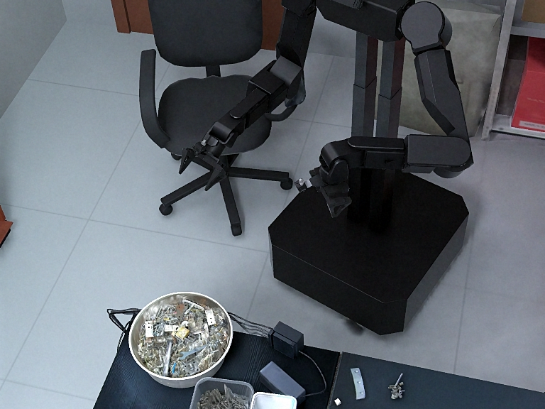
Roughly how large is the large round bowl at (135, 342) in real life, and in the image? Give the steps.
True span ≈ 27.8 cm
Edges: (147, 372), (217, 302)
Span in pixels = √((217 − 147)² + (372 − 302)²) = 99 px
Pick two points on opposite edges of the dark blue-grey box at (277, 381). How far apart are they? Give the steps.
True span ≈ 13.4 cm
Edges: (263, 368), (301, 402)
Span in pixels = √((301 − 263)² + (402 − 368)²) = 51 px
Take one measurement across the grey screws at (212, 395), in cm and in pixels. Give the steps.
True span ≈ 6.6 cm
Edges: (201, 395), (226, 395)
Span in pixels = 226 − 201 = 25 px
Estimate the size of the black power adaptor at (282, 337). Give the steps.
True span ≈ 10.7 cm
Edges: (270, 330), (302, 349)
Span in pixels = √((302 − 270)² + (349 − 330)²) = 37 px
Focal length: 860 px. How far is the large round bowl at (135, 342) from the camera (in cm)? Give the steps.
Depth = focal length × true span ÷ span in pixels = 860 × 27.8 ÷ 99 = 241.5 cm
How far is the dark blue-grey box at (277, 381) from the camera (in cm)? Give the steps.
Depth = focal length × true span ÷ span in pixels = 860 × 13.4 ÷ 51 = 226.0 cm
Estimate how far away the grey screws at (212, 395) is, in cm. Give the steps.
Depth = focal length × true span ÷ span in pixels = 860 × 6.6 ÷ 25 = 227.0 cm
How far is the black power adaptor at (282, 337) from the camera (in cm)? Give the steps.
Depth = focal length × true span ÷ span in pixels = 860 × 10.7 ÷ 37 = 248.7 cm
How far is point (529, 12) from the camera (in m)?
3.393
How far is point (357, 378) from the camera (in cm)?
229.7
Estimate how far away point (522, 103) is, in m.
3.710
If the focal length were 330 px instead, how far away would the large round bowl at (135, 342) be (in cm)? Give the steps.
Depth = focal length × true span ÷ span in pixels = 330 × 27.8 ÷ 99 = 92.7 cm
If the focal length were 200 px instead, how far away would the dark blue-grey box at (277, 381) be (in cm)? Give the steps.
Depth = focal length × true span ÷ span in pixels = 200 × 13.4 ÷ 51 = 52.5 cm
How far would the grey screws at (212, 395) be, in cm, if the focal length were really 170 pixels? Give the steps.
Depth = focal length × true span ÷ span in pixels = 170 × 6.6 ÷ 25 = 44.9 cm
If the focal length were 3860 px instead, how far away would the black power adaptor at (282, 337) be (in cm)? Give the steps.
Depth = focal length × true span ÷ span in pixels = 3860 × 10.7 ÷ 37 = 1116.3 cm
